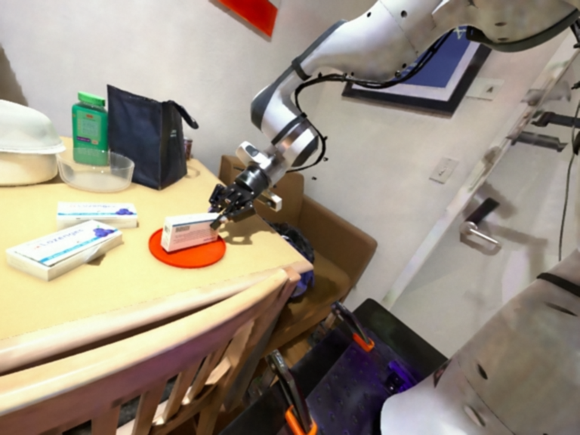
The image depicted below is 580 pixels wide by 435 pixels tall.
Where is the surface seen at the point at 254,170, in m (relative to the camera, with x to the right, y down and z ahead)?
(-0.087, -0.116, 0.516)

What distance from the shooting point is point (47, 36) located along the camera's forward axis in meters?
0.661

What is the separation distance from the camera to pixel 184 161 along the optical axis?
0.836 meters

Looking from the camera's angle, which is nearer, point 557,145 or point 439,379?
point 439,379

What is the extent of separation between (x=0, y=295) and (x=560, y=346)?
591 millimetres

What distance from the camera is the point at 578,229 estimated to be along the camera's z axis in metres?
0.134

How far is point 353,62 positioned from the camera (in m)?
0.355

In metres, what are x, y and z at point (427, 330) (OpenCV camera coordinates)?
(0.754, 0.618, 1.147)

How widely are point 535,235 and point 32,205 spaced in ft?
5.232

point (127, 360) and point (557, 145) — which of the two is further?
point (557, 145)

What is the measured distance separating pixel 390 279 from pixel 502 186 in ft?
2.181

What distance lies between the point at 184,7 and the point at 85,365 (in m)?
1.178

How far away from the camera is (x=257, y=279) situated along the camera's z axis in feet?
1.520

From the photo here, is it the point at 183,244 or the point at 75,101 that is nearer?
the point at 183,244

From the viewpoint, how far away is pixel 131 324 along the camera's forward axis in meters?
0.301

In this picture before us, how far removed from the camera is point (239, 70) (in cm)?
106.1

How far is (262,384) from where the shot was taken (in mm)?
337

